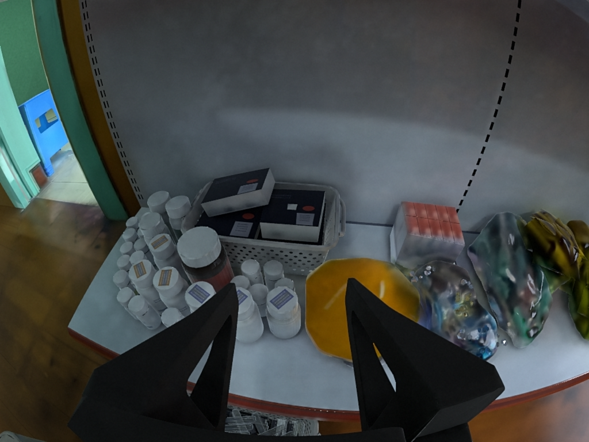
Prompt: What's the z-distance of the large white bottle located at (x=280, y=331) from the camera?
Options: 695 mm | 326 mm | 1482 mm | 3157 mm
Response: 326 mm

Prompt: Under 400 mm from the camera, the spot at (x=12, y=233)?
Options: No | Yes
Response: No

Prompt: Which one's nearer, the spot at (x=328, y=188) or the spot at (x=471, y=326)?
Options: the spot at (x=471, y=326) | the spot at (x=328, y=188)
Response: the spot at (x=471, y=326)

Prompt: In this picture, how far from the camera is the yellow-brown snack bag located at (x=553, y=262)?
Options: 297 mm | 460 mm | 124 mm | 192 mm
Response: 297 mm

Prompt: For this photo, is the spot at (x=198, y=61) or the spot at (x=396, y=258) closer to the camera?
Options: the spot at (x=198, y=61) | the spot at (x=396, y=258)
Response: the spot at (x=198, y=61)

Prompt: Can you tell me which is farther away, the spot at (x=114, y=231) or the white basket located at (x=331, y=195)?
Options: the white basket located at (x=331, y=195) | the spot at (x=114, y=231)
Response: the spot at (x=114, y=231)

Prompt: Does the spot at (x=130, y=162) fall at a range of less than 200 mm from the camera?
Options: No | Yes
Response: No

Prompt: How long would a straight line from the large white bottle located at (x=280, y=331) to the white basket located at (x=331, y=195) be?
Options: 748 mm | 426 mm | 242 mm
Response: 242 mm

